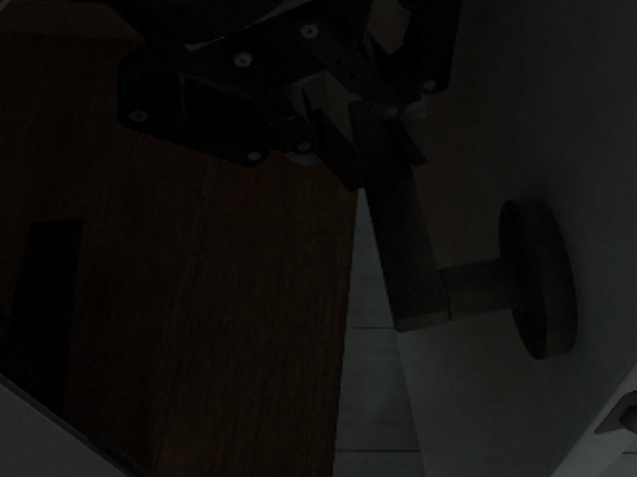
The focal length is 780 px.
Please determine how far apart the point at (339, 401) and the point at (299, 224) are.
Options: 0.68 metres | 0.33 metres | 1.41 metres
0.33 metres
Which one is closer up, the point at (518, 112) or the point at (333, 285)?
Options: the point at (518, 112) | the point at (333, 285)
the point at (518, 112)
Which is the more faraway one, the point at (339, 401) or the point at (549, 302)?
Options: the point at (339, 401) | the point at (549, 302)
the point at (339, 401)
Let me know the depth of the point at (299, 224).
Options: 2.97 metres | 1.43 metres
1.43 metres
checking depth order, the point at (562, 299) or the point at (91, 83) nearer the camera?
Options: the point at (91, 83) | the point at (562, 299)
the point at (562, 299)
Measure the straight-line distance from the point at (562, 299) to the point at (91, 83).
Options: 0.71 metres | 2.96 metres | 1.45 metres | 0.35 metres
1.45 metres
